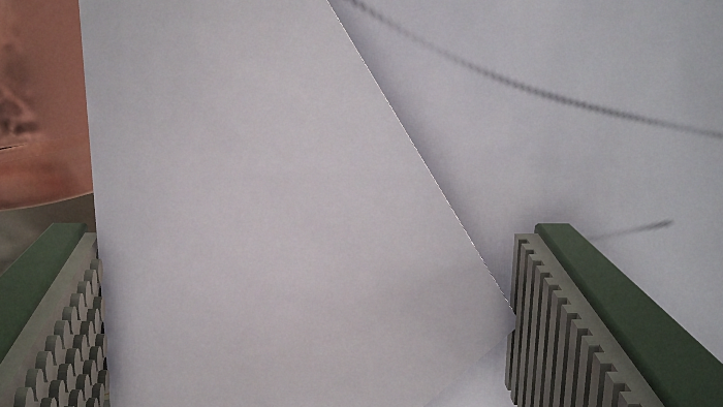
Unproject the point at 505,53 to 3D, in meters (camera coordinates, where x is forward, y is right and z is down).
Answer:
(0.150, 0.021, -0.021)

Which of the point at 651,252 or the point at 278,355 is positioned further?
the point at 651,252

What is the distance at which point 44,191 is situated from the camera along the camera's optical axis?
0.55 meters

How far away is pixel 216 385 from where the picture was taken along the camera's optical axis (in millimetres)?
136

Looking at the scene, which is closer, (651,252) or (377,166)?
(377,166)

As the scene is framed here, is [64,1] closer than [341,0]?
No

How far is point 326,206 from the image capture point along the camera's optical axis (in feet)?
0.43

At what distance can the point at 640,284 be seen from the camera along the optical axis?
16.2 cm

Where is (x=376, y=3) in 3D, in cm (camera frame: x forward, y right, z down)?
(14.7, 0.2, -2.8)

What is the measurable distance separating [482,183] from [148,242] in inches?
2.06

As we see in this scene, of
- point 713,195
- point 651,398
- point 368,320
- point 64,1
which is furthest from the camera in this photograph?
point 64,1

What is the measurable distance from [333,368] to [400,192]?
0.03m

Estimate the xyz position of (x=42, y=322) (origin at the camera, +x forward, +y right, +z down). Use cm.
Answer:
(10.4, -3.3, 1.2)

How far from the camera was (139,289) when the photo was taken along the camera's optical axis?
0.433 feet

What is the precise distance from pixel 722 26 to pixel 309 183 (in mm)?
66

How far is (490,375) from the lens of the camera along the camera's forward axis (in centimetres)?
16.5

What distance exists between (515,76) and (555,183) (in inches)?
0.68

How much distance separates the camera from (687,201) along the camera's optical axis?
0.16m

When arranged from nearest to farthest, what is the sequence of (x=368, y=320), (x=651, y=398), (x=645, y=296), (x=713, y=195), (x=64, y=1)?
(x=651, y=398)
(x=645, y=296)
(x=368, y=320)
(x=713, y=195)
(x=64, y=1)

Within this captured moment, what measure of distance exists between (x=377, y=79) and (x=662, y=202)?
0.05m

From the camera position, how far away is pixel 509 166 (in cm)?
15.5

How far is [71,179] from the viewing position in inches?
21.54

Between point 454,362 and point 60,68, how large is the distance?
0.49 metres
